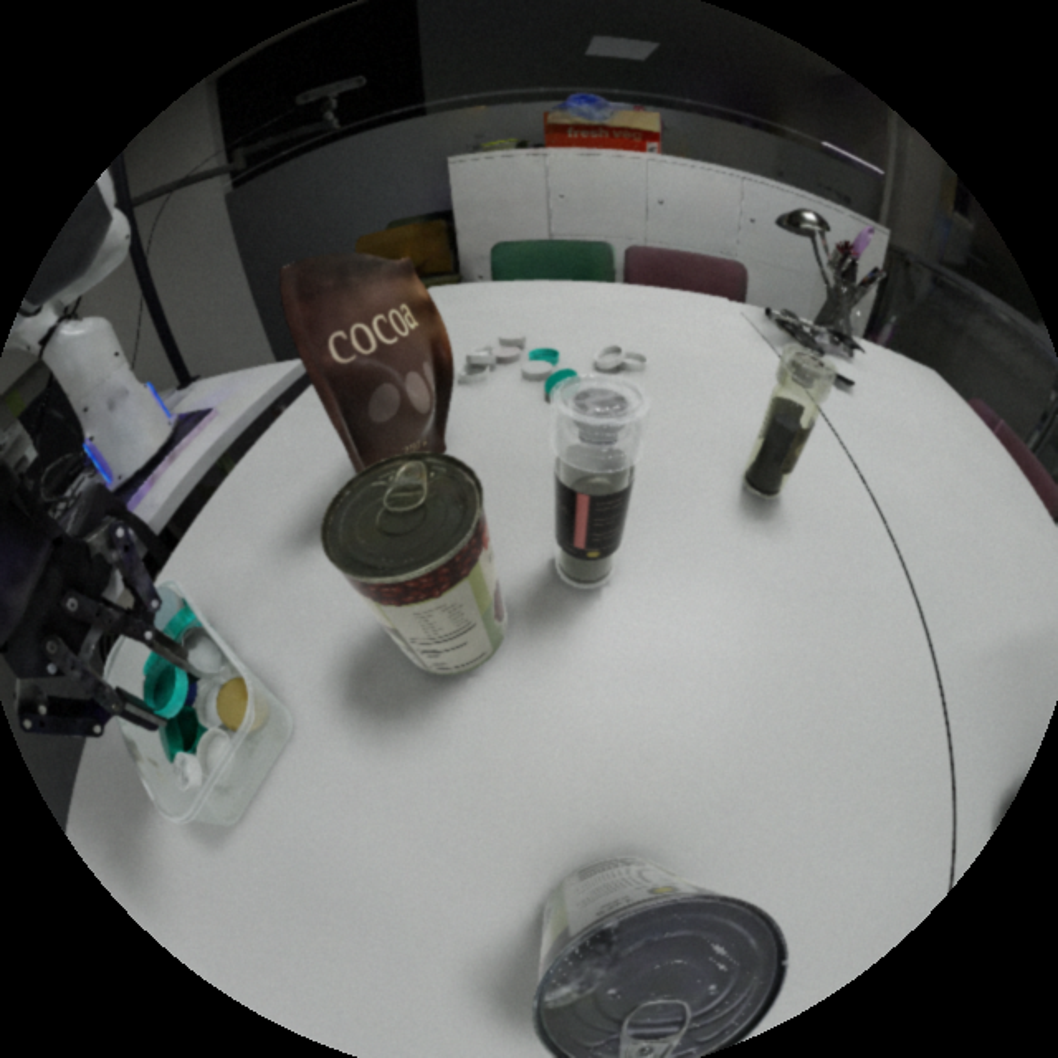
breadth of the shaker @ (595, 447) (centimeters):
4.1
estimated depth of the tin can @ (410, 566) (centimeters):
14.2
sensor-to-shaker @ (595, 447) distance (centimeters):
16.0
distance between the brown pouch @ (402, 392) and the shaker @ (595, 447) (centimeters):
18.1
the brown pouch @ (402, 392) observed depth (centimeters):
27.0
